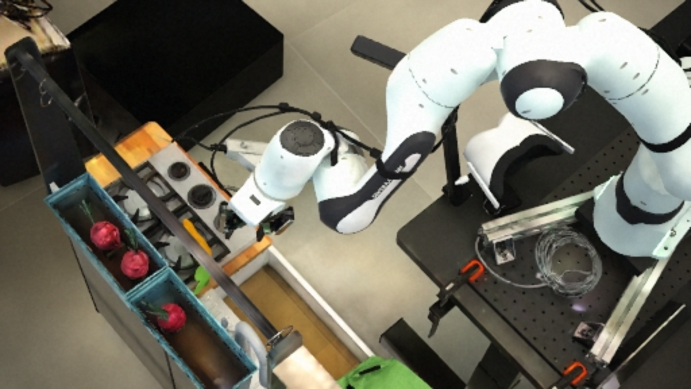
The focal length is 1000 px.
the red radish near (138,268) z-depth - 1.86 metres
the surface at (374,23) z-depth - 3.10 metres
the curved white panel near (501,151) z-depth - 1.87 metres
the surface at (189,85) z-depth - 2.71 metres
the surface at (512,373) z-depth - 2.09 metres
